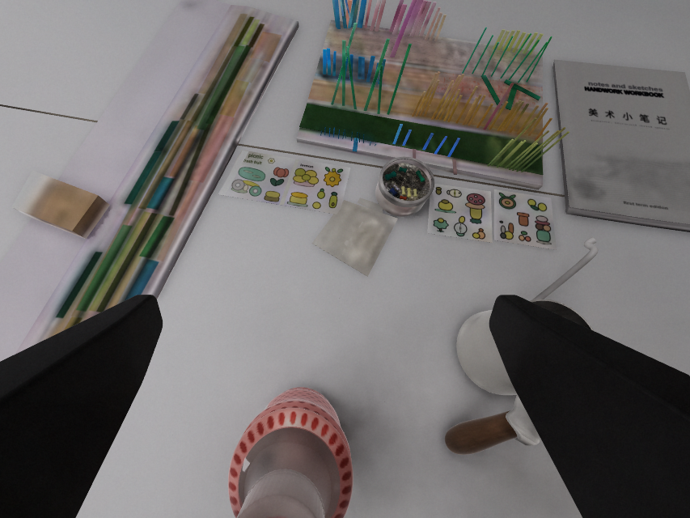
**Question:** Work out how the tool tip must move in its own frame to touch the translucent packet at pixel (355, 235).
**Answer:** right by 4.0 cm, down by 9.6 cm and forward by 26.9 cm

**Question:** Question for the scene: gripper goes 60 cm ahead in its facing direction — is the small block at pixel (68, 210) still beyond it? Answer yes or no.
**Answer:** no

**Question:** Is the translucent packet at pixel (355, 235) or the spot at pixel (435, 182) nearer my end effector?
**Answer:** the translucent packet at pixel (355, 235)

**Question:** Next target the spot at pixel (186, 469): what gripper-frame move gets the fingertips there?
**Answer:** left by 12.2 cm, down by 25.6 cm and forward by 10.4 cm

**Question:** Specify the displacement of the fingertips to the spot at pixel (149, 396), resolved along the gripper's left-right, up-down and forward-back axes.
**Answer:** left by 16.7 cm, down by 21.4 cm and forward by 14.8 cm

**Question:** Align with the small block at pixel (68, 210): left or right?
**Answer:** left

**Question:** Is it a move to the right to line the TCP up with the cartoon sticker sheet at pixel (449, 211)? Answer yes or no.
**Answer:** yes

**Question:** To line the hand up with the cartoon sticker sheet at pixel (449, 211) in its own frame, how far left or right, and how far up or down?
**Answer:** right by 15.2 cm and down by 7.7 cm

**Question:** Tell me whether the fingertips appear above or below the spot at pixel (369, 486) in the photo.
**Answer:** above

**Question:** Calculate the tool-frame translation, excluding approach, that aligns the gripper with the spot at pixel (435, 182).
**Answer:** right by 14.2 cm and down by 5.1 cm

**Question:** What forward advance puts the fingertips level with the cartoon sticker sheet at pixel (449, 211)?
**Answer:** 29.6 cm

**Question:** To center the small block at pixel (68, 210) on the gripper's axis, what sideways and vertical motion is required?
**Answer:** left by 27.5 cm and down by 6.6 cm

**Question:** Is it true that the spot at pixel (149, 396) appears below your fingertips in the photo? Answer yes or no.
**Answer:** yes

